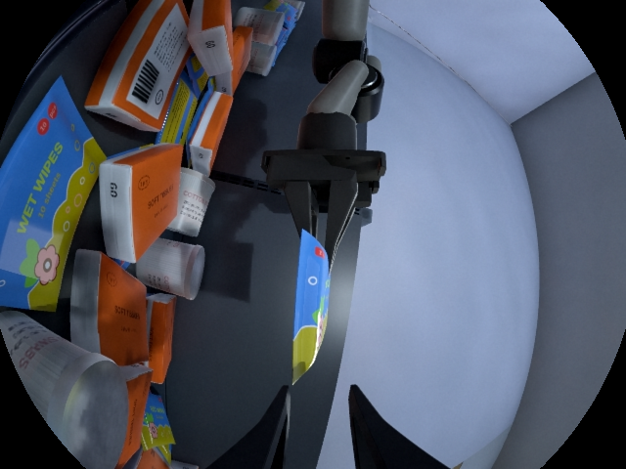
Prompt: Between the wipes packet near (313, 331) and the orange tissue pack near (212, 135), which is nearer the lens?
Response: The wipes packet

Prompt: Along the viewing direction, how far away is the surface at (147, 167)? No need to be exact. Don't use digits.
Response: Fourteen centimetres

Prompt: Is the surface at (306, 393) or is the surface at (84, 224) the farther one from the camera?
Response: The surface at (306, 393)

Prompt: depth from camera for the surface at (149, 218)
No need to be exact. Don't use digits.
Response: Sixteen centimetres

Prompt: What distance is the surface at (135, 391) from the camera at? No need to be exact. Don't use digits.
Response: Twelve centimetres

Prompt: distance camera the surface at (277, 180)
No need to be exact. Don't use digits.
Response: Seventeen centimetres

